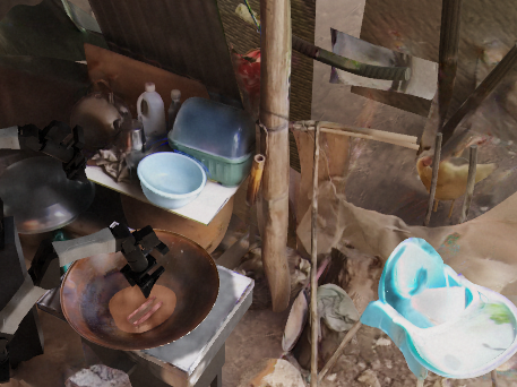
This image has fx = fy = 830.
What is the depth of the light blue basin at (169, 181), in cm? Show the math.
Real span: about 24.3 cm
Edges: (142, 188), (202, 168)
Apparent span = sqrt((202 - 142)^2 + (188 - 168)^2) = 63 px
Depth = focal length * real span / apparent span = 830 * 24.3 / 63 = 320.1 cm
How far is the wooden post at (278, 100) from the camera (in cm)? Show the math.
Real span: about 10.2 cm
Edges: (260, 101), (289, 100)
Apparent span = sqrt((289 - 260)^2 + (101 - 100)^2) = 29 px
Depth = focal length * real span / apparent span = 830 * 10.2 / 29 = 291.9 cm
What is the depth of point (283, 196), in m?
3.200
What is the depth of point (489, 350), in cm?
288.9
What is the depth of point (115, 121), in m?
3.332
